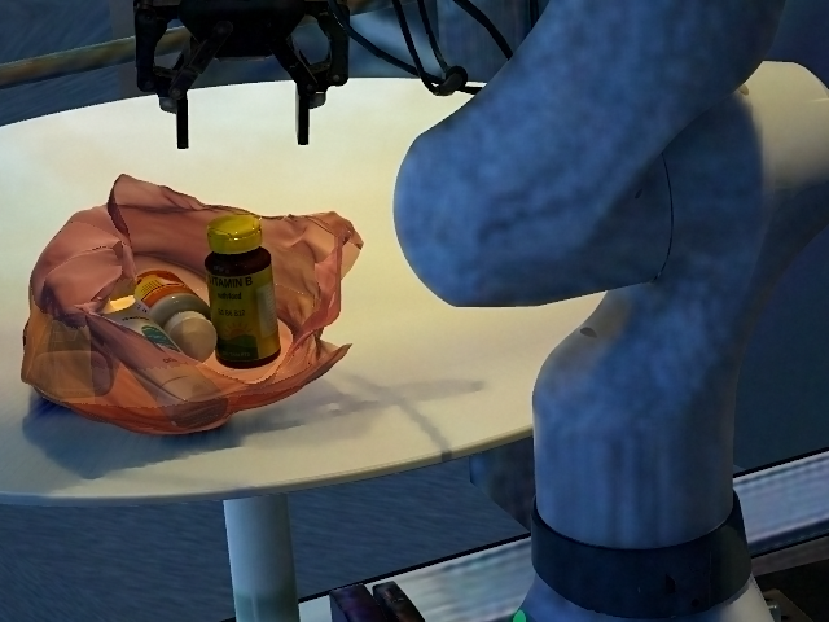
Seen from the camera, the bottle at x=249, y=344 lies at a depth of one hundred ninety-eight centimetres.
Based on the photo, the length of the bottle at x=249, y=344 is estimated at nine centimetres.
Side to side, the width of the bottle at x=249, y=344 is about five centimetres.
